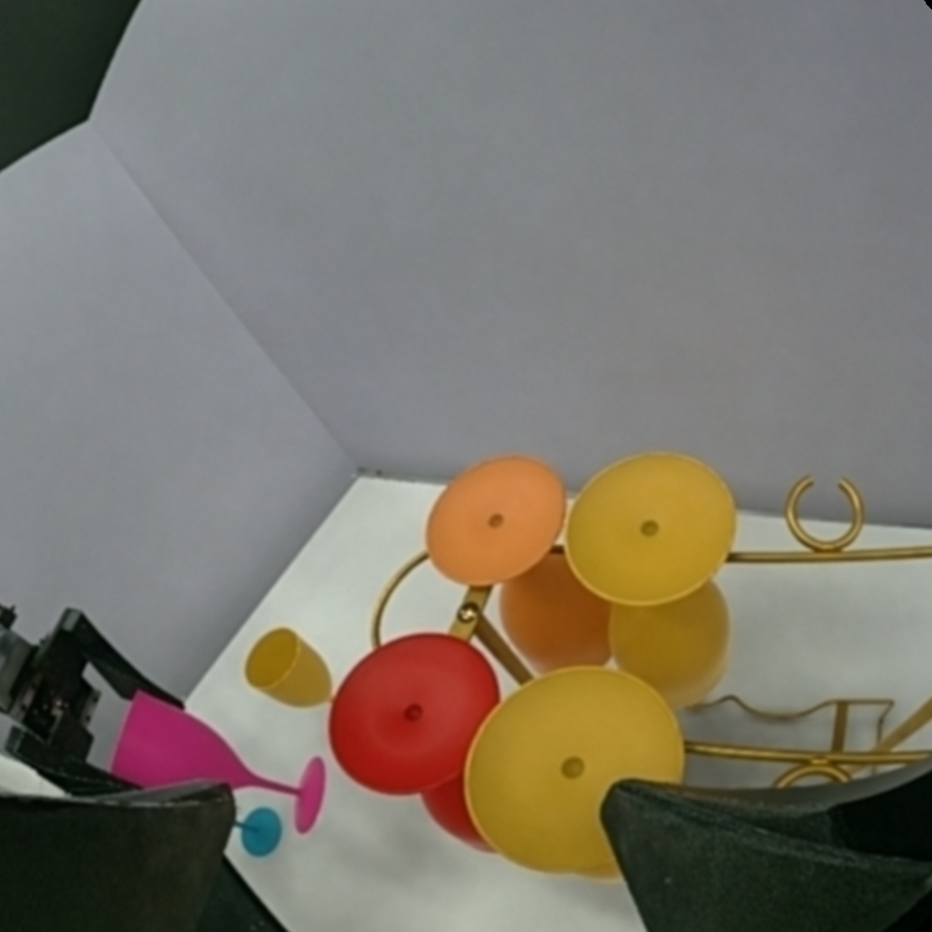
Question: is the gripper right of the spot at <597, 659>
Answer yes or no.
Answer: no

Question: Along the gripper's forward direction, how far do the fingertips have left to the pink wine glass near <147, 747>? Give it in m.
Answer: 0.146 metres

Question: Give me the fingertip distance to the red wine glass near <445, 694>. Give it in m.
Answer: 0.092 metres

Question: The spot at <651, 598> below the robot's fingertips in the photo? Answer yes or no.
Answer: no

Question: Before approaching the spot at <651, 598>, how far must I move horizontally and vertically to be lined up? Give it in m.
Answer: right 0.089 metres, up 0.006 metres

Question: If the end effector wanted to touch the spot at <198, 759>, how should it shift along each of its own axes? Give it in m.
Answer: left 0.159 metres, down 0.193 metres, forward 0.158 metres

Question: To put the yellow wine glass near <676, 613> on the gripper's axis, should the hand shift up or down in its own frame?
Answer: down

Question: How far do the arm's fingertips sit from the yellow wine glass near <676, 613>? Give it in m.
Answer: 0.176 metres

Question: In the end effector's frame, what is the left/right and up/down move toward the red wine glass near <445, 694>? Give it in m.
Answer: right 0.013 metres, down 0.040 metres

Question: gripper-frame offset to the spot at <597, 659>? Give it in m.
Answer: right 0.128 metres, down 0.106 metres, forward 0.180 metres

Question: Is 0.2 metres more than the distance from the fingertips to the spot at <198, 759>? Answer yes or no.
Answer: no

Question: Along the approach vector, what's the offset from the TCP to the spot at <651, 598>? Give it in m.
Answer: 0.072 metres

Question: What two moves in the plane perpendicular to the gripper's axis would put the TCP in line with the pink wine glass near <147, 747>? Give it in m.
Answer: left 0.191 metres, down 0.175 metres

